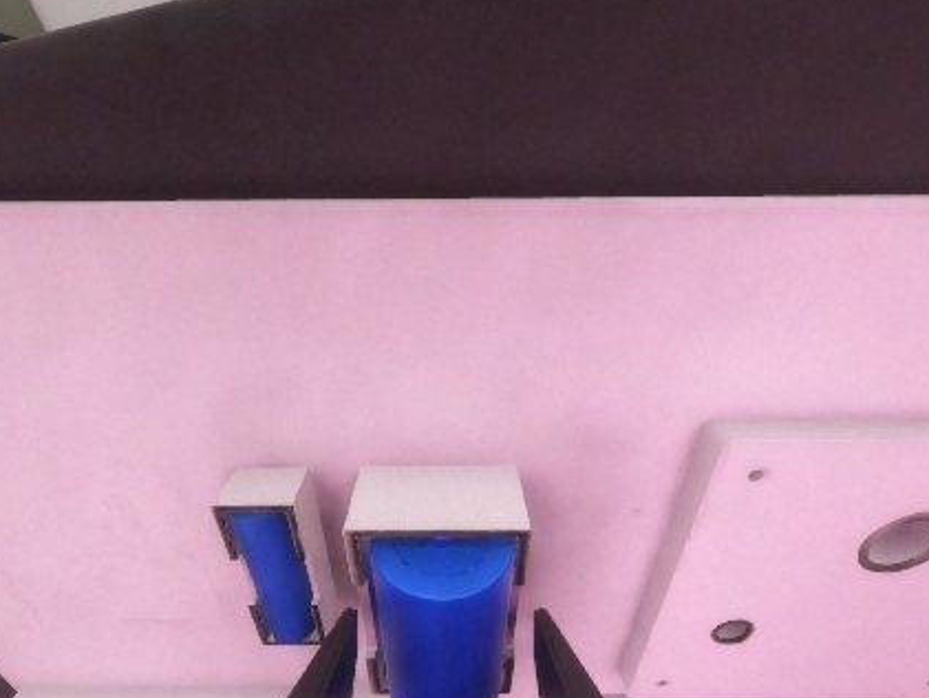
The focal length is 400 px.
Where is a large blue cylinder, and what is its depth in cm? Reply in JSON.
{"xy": [424, 612], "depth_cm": 7.8}
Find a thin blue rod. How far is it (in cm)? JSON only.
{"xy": [285, 573], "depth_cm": 10.2}
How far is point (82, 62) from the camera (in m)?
0.072
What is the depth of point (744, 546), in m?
0.104
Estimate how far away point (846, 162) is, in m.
0.077
